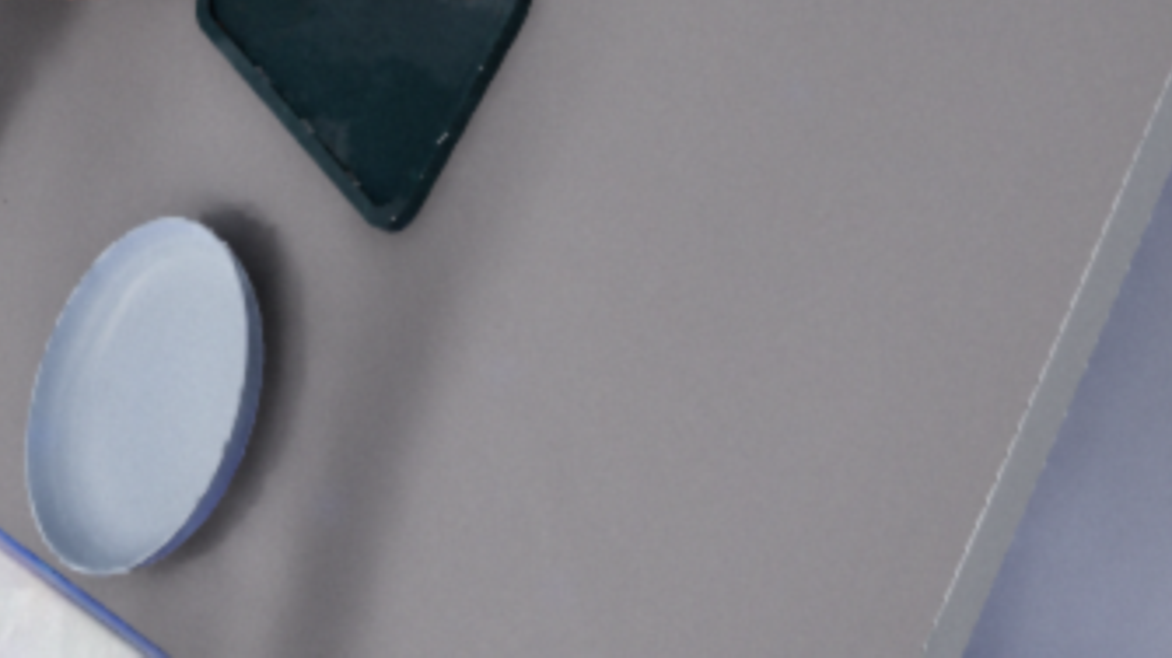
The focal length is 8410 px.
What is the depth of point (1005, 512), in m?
3.967
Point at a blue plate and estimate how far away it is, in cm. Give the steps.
Position in the image: (96, 491)
Edges: (86, 573), (202, 226)
Size in pixels = sqrt((202 - 86)^2 + (573 - 226)^2) = 366 px
True size ≈ 19.7 cm
Distance = focal length * true size / size in pixels = 8410 * 19.7 / 366 = 452.7 cm
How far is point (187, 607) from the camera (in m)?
4.465
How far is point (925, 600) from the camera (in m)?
3.978
